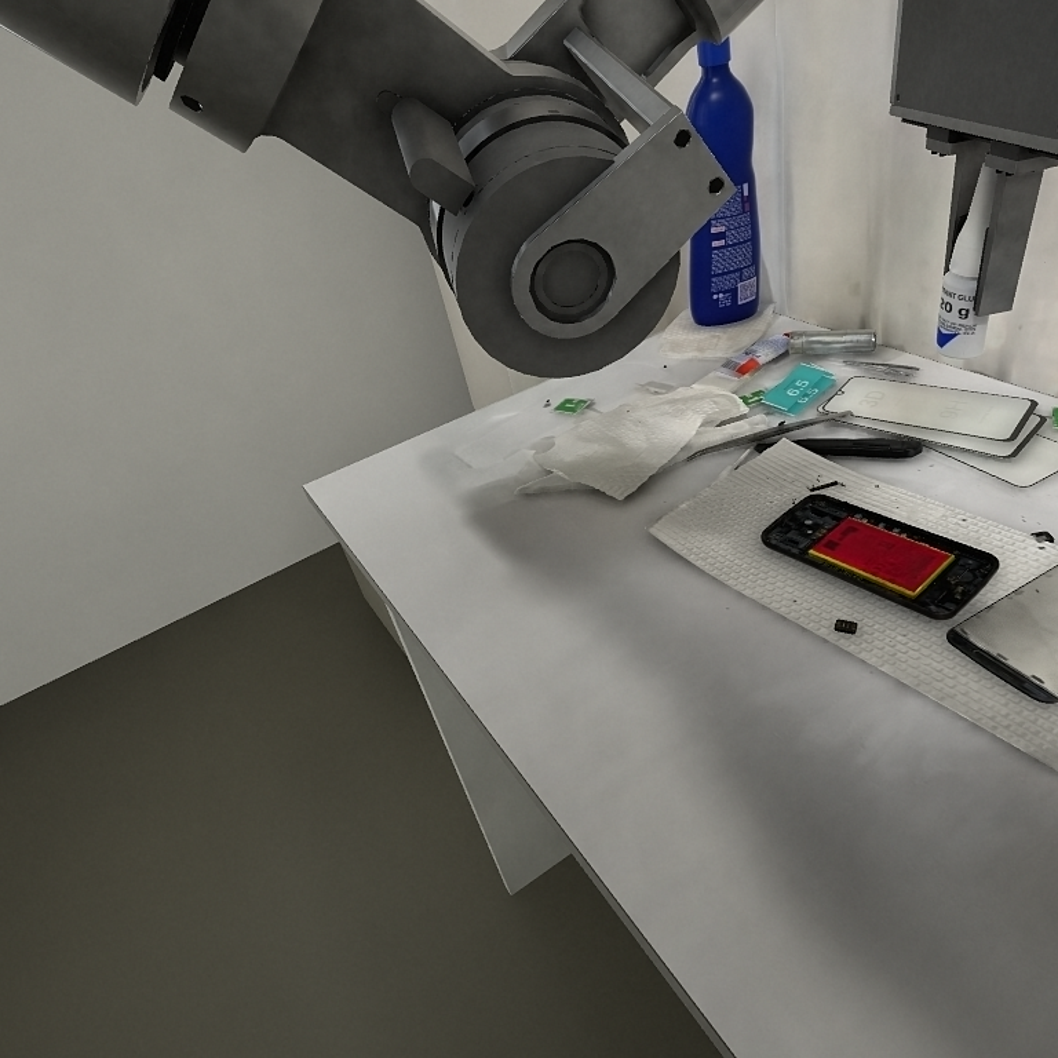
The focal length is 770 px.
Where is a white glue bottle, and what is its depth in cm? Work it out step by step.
Position in the image: (959, 295)
Edge pixels: (958, 359), (968, 277)
Apparent size = √((968 - 958)² + (359 - 277)²) = 83 px
Real size ≈ 4.9 cm
Depth = focal length × real size / apparent size = 770 × 4.9 / 83 = 45.5 cm
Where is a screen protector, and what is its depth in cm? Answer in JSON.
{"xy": [1051, 455], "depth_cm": 57.7}
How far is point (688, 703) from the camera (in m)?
0.459
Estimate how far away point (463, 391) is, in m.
2.084
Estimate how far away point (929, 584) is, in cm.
48.8
